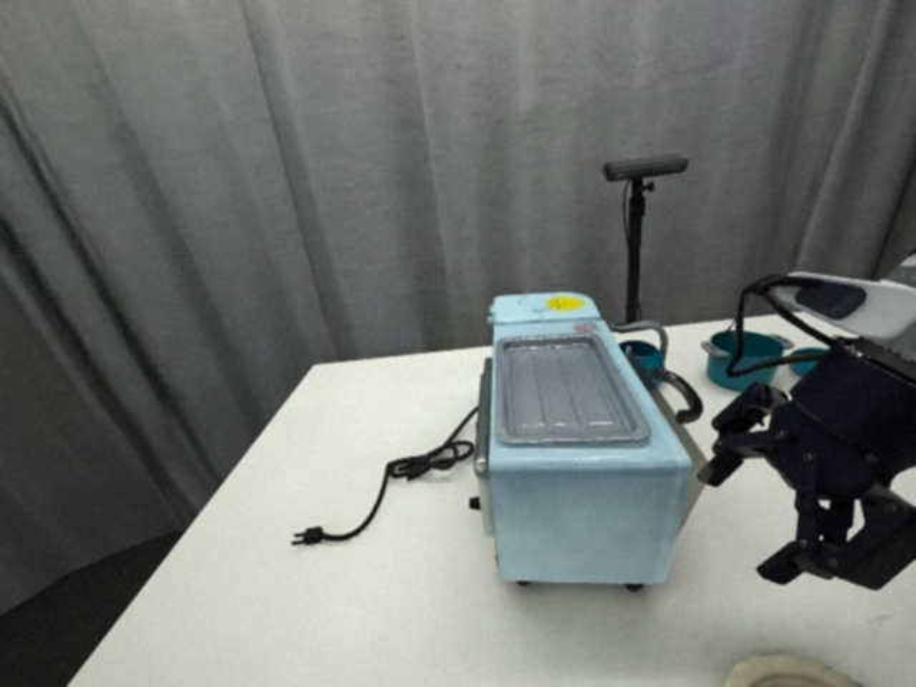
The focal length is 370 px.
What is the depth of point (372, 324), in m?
1.22
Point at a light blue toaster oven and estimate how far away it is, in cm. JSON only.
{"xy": [634, 536], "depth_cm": 36.2}
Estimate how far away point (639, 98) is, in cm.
89.9
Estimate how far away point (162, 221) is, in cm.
106.9
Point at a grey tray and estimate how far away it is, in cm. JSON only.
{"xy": [577, 371], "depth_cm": 46.9}
